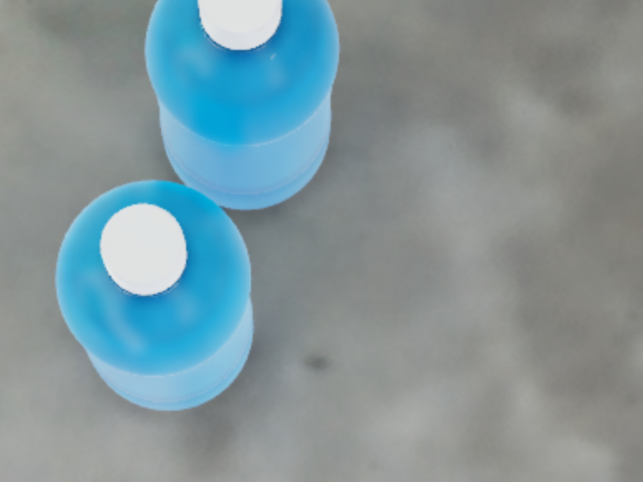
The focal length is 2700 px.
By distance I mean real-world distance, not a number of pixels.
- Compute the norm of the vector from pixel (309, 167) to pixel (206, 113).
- Around 0.165 metres.
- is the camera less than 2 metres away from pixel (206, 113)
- Yes.
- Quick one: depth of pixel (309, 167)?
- Around 1.212 metres.
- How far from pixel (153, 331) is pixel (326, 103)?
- Around 0.152 metres.
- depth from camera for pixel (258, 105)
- Around 1.045 metres.
